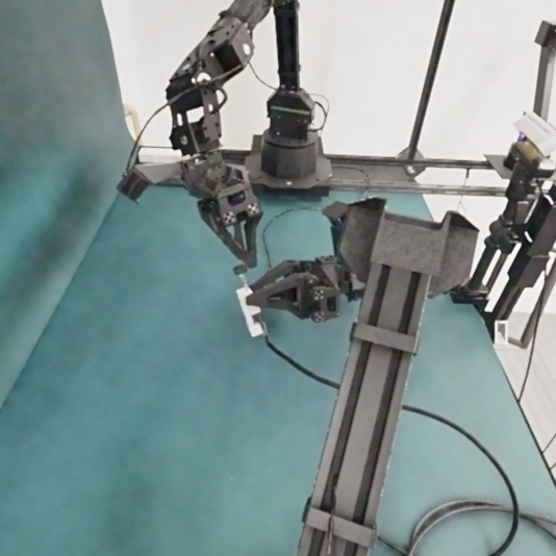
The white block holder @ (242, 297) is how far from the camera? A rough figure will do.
59 cm.

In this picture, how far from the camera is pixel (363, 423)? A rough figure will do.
27 cm.

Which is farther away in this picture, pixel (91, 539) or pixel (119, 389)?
Pixel (119, 389).

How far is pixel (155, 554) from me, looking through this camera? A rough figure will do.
44 cm.

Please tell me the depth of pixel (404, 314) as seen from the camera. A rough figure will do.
29 cm.

